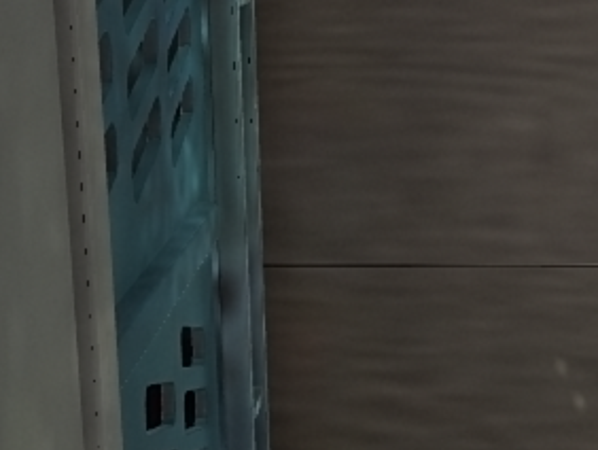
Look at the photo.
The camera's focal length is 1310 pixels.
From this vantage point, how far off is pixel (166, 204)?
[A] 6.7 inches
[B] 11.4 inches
A
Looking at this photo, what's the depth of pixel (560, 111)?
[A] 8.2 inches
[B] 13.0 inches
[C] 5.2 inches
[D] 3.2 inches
A
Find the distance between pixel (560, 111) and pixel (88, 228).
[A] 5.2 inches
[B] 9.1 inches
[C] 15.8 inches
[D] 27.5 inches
A
